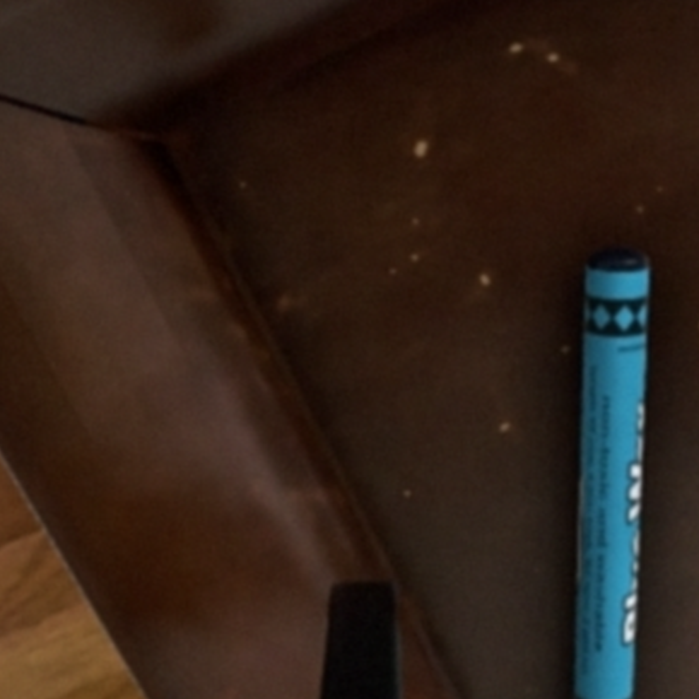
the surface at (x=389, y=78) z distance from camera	20.2 cm
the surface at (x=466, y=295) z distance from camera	20.9 cm
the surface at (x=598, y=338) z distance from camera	20.2 cm
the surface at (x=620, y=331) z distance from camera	20.1 cm
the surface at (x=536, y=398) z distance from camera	21.2 cm
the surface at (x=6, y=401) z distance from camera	18.4 cm
